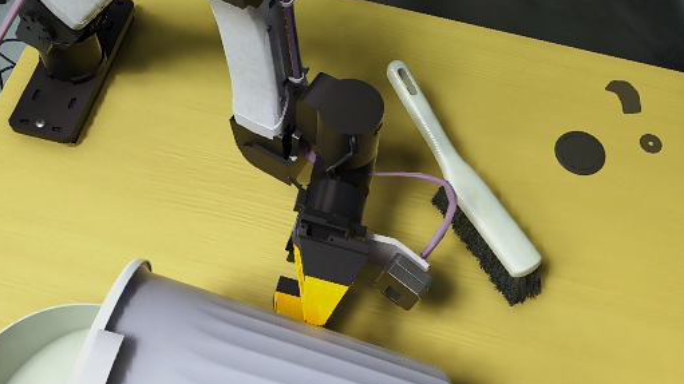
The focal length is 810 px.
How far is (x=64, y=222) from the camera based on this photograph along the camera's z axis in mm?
832

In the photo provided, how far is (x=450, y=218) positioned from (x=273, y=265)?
0.630ft

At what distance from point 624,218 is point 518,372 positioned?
220mm

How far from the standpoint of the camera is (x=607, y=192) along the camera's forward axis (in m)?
0.884

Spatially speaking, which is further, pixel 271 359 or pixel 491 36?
pixel 491 36

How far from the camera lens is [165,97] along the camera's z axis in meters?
0.914

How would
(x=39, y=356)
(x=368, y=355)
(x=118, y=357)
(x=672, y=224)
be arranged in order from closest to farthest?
(x=118, y=357) → (x=368, y=355) → (x=39, y=356) → (x=672, y=224)

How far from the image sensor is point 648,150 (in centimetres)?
91.4

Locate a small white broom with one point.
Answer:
[493,242]

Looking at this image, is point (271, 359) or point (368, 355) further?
point (368, 355)

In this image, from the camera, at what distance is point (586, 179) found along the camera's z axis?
0.891m

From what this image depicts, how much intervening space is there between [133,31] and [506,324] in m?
0.543

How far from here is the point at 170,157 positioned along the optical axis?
0.877 m

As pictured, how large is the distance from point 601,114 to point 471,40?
17.8 cm

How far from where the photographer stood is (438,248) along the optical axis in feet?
2.756

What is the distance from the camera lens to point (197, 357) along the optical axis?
538 mm

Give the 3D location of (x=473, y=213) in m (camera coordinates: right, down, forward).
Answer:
(0.131, 0.021, 0.799)

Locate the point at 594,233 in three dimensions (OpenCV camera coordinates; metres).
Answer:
(0.273, 0.045, 0.858)
